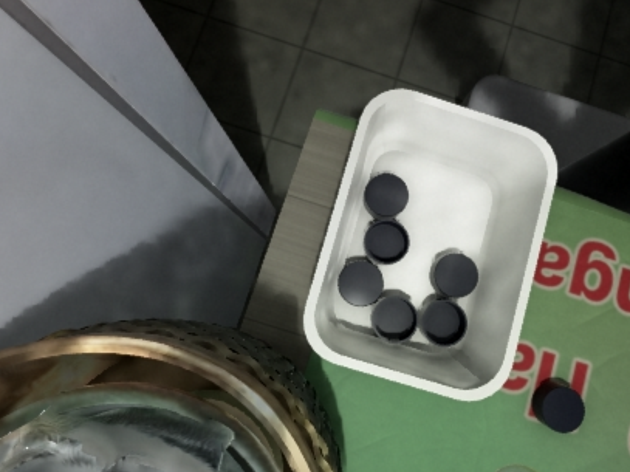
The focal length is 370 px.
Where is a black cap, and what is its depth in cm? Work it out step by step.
Position in the image: (441, 330)
Opposite edges: (442, 299), (442, 346)
Apparent size = 346 - 299 = 47 px
Physical size ~ 4.2 cm
Depth = focal length * physical size / apparent size = 370 * 4.2 / 47 = 33.1 cm
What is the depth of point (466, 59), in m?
1.158
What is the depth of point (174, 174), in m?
0.449
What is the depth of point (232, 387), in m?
0.203
